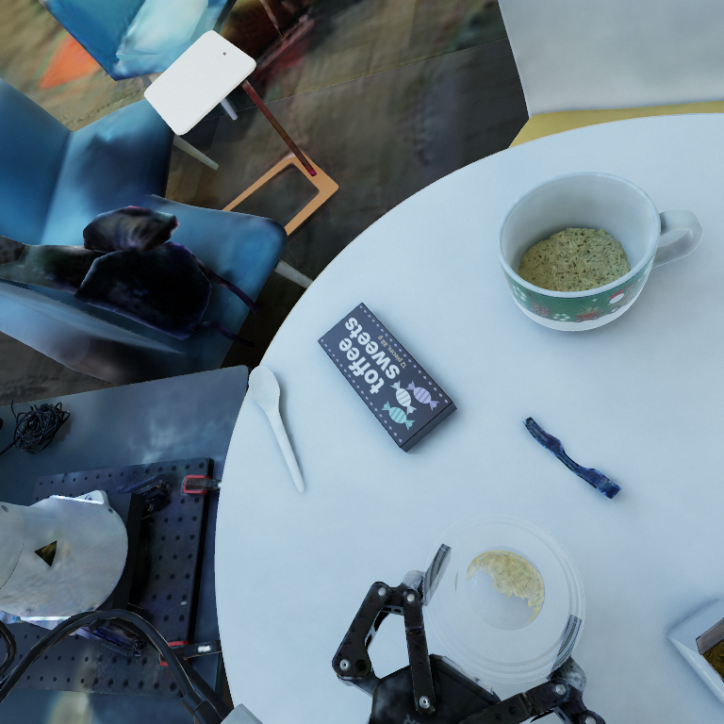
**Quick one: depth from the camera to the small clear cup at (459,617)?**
~13.3 in

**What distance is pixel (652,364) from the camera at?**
~16.5 in

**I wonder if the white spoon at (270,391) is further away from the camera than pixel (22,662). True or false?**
true

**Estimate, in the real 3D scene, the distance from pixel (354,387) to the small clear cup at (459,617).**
~8.9 in

